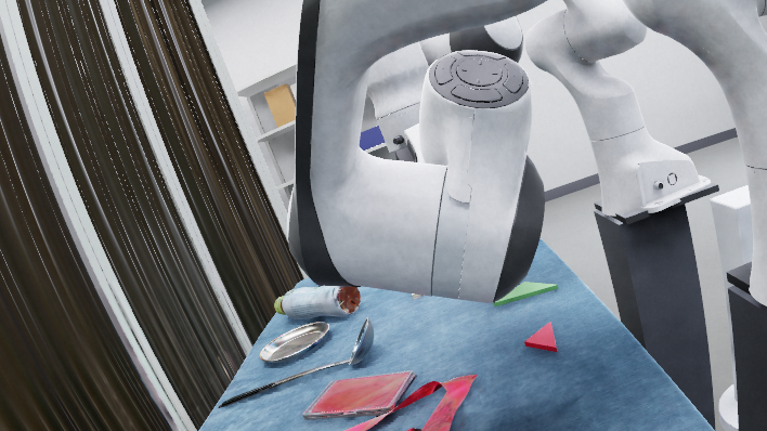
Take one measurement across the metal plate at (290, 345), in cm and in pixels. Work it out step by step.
Physical size ≈ 13.2 cm
Edge pixels: (262, 359), (329, 326)
Size in the image = √((329 - 262)² + (359 - 326)²) = 75 px
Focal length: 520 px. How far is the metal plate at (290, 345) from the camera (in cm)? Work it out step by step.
Distance from the camera = focal length · physical size / size in the image = 520 · 13.2 / 75 = 91.5 cm
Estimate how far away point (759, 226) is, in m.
0.423
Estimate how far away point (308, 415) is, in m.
0.614
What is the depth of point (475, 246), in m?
0.328
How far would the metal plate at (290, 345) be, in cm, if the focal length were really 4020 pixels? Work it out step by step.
Distance from the camera = focal length · physical size / size in the image = 4020 · 13.2 / 75 = 707.5 cm
